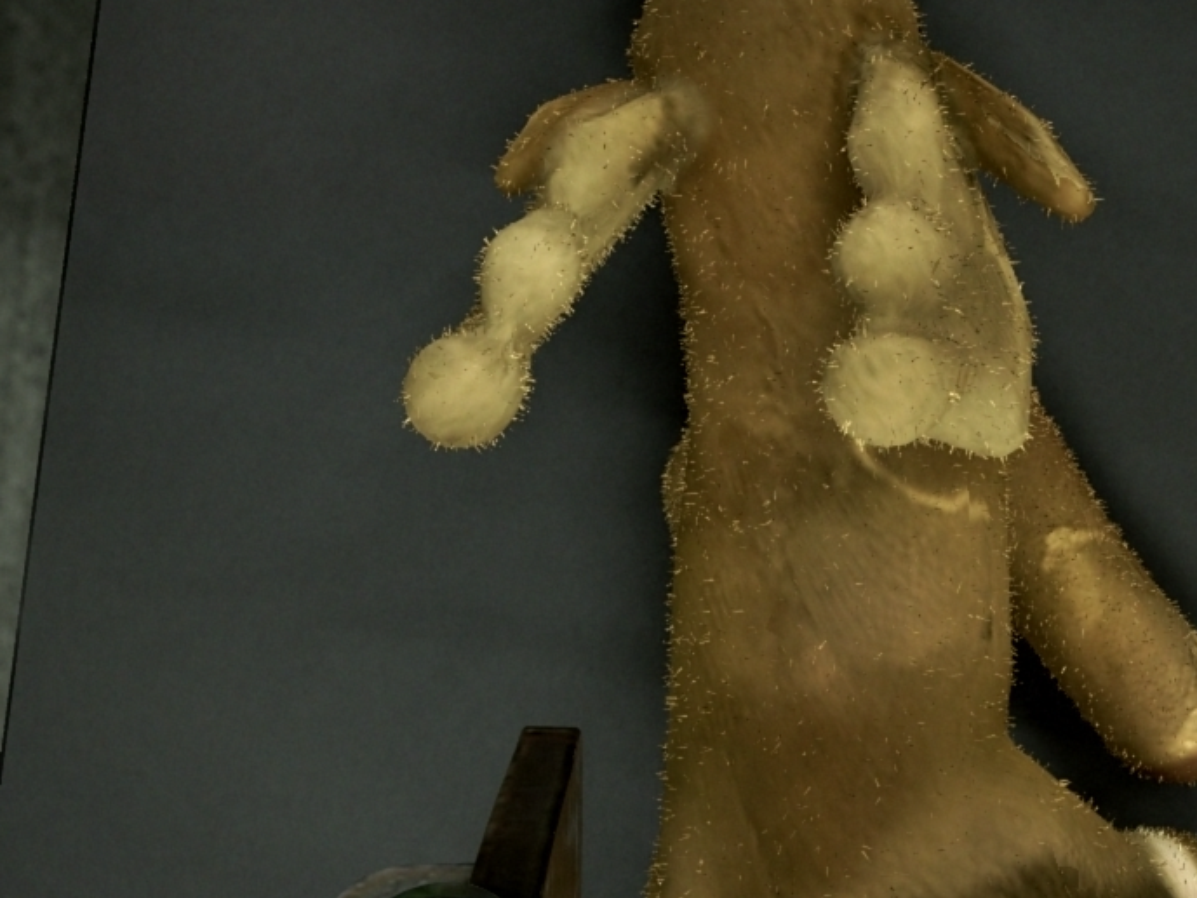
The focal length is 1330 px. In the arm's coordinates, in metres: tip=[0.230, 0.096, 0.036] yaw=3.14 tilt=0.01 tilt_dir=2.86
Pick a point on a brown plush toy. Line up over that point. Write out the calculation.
Brown plush toy: at (785, 63)
Where the gripper would land: (914, 724)
Gap right in the image ~ -0.018 m
Gap up in the image ~ 0.087 m
Image right, in the arm's axes = (cos(yaw), sin(yaw)) = (cos(3.14), sin(3.14)) = (-1.000, 0.002)
Image up, in the arm's axes = (-sin(yaw), cos(yaw)) = (-0.002, -1.000)
Move = gap right * image right + gap up * image up = -0.018 * (-1.000, 0.002) + 0.087 * (-0.002, -1.000) = (0.018, -0.087) m
Target = tip + move = (0.230, 0.096) + (0.018, -0.087) = (0.248, 0.009) m
Length of the move = sqrt(0.018**2 + (-0.087)**2) = 0.089 m
Already lined up (within 0.02 m)? 0.089 >= 0.02, so no
